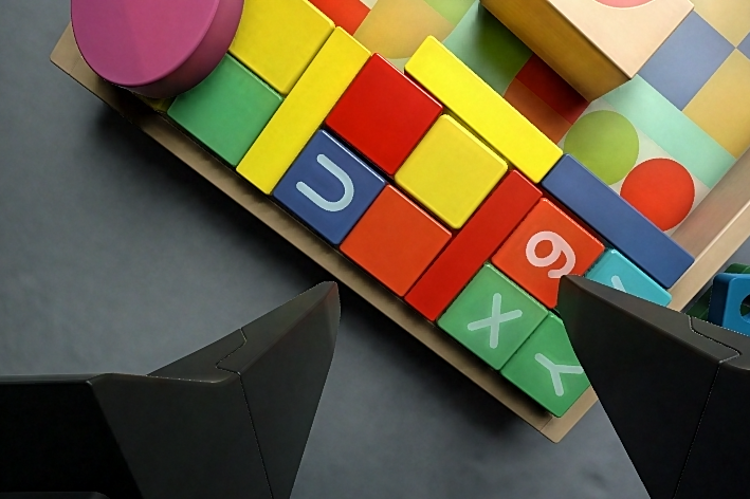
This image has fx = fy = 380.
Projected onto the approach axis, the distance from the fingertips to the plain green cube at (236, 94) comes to 3.9cm.
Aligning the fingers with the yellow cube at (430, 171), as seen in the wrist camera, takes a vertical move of 3.0cm up.
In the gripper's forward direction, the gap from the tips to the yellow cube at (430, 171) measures 3.2cm.
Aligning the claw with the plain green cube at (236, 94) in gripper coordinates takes 6.9cm to the left and 5.4cm up.
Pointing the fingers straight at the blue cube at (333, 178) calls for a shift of 3.7cm to the left and 2.8cm up.
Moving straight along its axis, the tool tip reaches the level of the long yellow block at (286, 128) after 3.6cm.
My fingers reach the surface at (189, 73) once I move 8.0cm to the left, 6.0cm up and 3.2cm forward.
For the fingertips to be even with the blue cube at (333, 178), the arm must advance 3.1cm.
